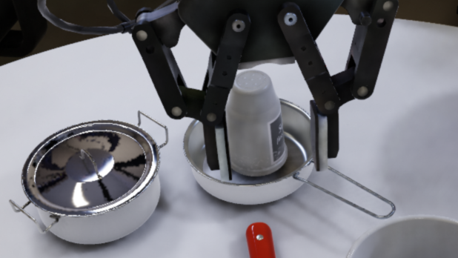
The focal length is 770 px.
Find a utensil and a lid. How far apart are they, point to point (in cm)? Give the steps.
Utensil: at (260, 246), depth ≈ 50.5 cm
Lid: at (80, 167), depth ≈ 54.9 cm
Gap across the image ≈ 13.2 cm
Depth gap = 54.9 - 50.5 = 4.4 cm
Straight-line distance = √(gap across the image² + depth gap²) = √(13.2² + 4.4²) = 13.9 cm
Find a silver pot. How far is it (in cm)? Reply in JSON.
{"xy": [92, 230], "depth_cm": 52.8}
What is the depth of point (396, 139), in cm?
57.9
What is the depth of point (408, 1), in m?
2.00
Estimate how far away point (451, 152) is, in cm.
56.0
